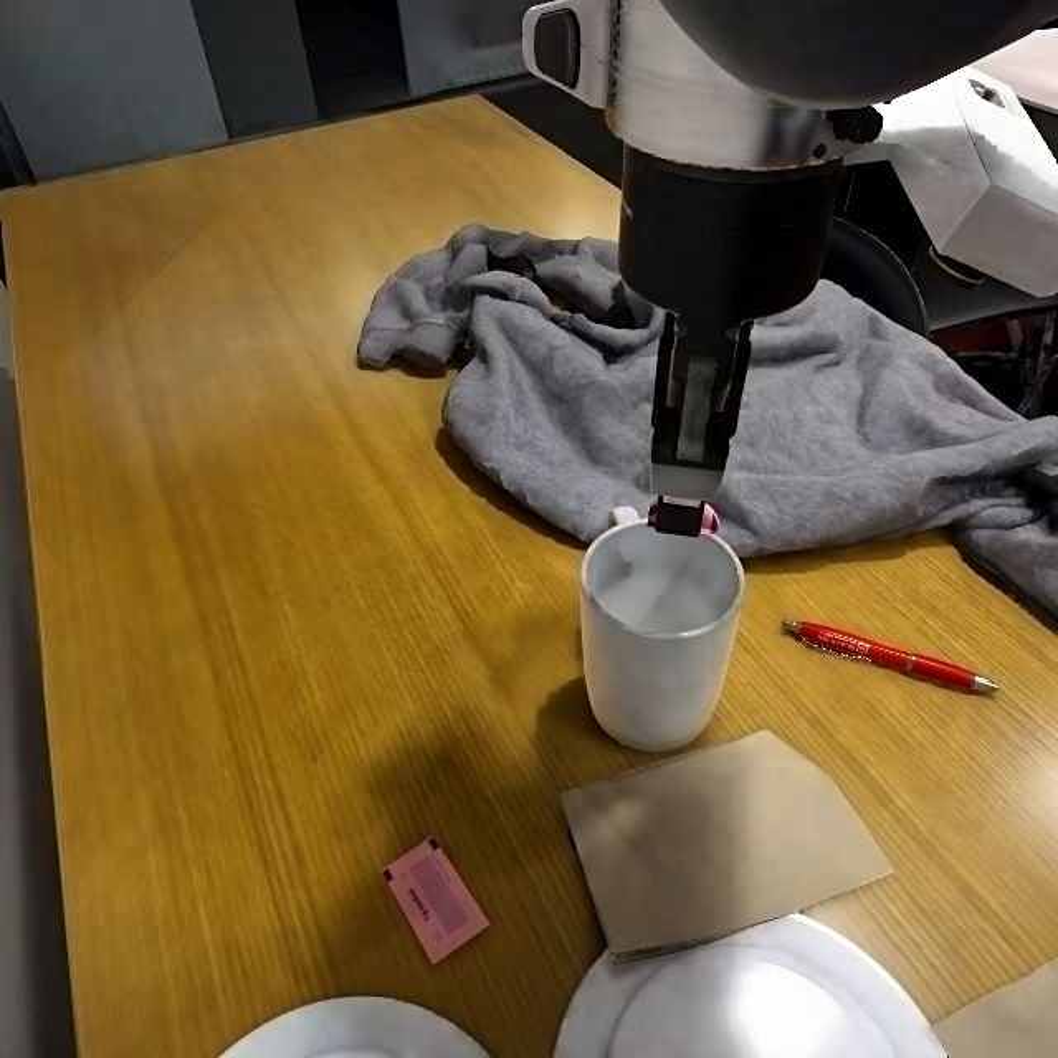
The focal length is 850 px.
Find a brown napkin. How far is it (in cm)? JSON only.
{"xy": [663, 885], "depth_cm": 46.3}
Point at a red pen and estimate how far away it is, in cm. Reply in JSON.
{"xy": [913, 662], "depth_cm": 55.0}
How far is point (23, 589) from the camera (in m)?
1.185
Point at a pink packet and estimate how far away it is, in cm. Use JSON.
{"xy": [442, 910], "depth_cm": 46.0}
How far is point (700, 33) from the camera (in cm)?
14.6
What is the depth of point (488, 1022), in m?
0.421
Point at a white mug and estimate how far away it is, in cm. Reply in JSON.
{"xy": [658, 605], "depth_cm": 54.3}
